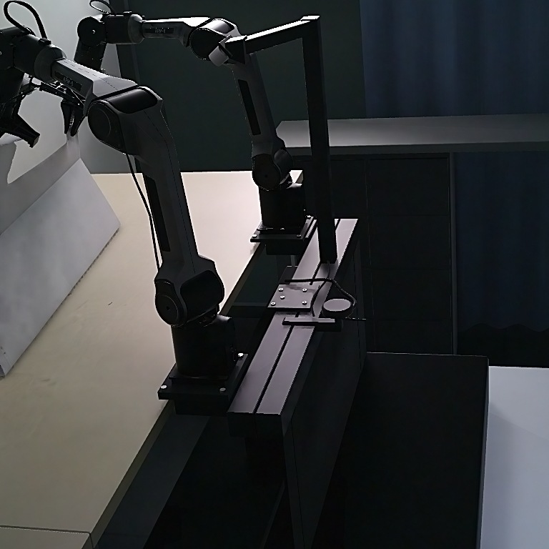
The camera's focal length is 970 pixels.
Does the gap between the lens and the spot at pixel <417, 121> exceed 1.9 m? Answer yes or no.
yes
If you stretched a string from the spot at pixel <376, 78> straight to the spot at pixel <414, 168>, how long would it be?
A string stretched from the spot at pixel <376, 78> to the spot at pixel <414, 168> would measure 0.4 m.
Of the spot at pixel <376, 78> and the spot at pixel <98, 48>, which lies nearer to the camera?
For the spot at pixel <376, 78> versus the spot at pixel <98, 48>, closer to the camera is the spot at pixel <98, 48>.
Quick check: how far is the spot at pixel <297, 174> from the spot at pixel <74, 414>?
The straight-line distance between the spot at pixel <297, 174> and the spot at pixel <74, 414> is 1.1 m.
